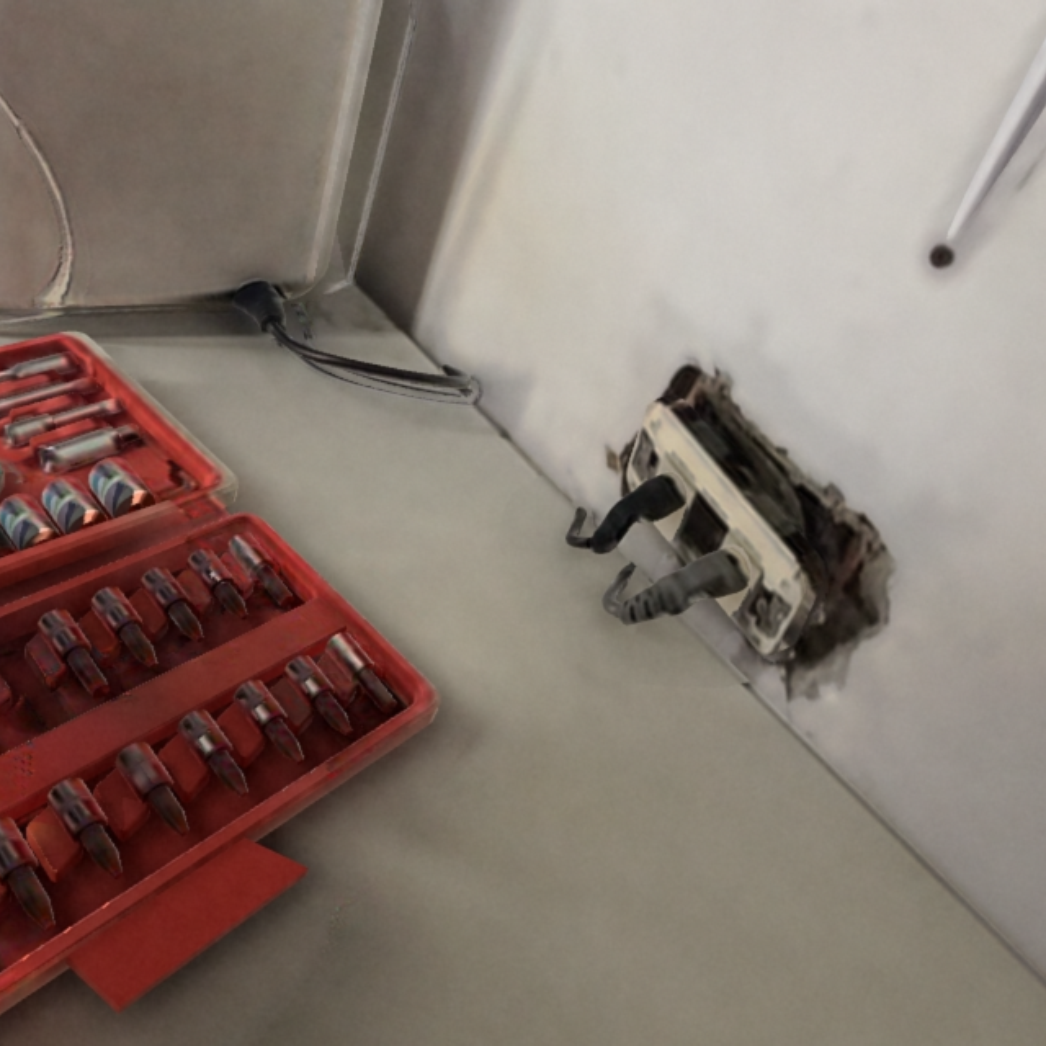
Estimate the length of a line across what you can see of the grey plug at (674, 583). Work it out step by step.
Actual size ≈ 7.0 cm
Opposite edges: (601, 599), (748, 568)
Size in pixels = sqrt((748 - 601)^2 + (599 - 568)^2) = 150 px
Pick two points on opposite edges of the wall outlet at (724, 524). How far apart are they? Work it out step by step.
Actual size ≈ 11.9 cm
Opposite edges: (641, 423), (804, 622)
Size in pixels = sqrt((804 - 641)^2 + (622 - 423)^2) = 257 px
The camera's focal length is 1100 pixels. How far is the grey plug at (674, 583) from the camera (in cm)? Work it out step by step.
Depth = focal length * actual size / size in pixels = 1100 * 7.0 / 150 = 51.3 cm
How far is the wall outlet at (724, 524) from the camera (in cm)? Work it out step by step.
Depth = focal length * actual size / size in pixels = 1100 * 11.9 / 257 = 50.9 cm
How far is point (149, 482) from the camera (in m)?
0.47
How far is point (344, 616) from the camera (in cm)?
44.0
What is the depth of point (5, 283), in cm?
53.9
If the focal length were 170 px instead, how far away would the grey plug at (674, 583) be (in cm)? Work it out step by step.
Depth = focal length * actual size / size in pixels = 170 * 7.0 / 150 = 7.9 cm
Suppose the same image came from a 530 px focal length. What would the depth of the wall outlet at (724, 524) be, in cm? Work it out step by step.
Depth = focal length * actual size / size in pixels = 530 * 11.9 / 257 = 24.5 cm
